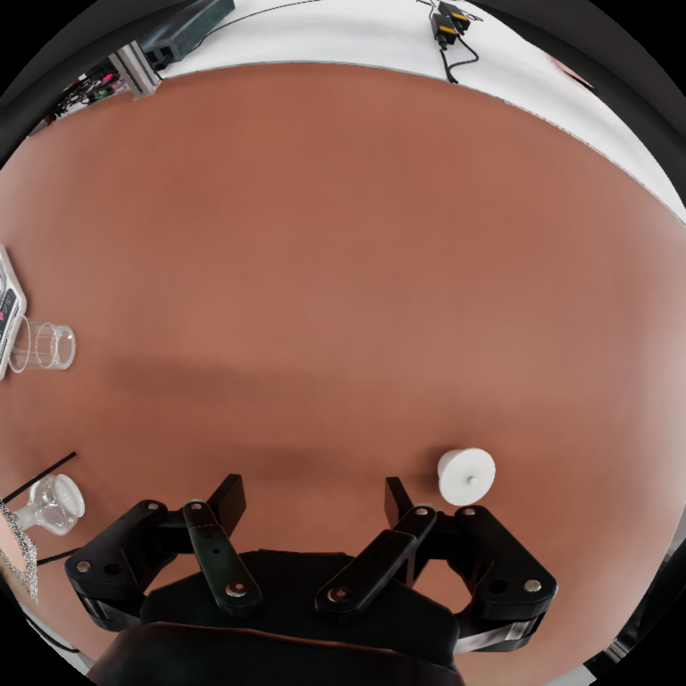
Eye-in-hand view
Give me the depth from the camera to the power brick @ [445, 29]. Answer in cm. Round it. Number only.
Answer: 26
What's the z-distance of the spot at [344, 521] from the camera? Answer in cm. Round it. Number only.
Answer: 23
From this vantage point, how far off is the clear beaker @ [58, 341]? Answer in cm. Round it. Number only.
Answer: 20
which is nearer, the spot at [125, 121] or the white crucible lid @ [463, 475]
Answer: white crucible lid @ [463, 475]
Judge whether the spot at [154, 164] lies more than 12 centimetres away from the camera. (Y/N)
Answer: Y
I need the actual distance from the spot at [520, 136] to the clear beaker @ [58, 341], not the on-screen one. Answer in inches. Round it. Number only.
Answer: 24
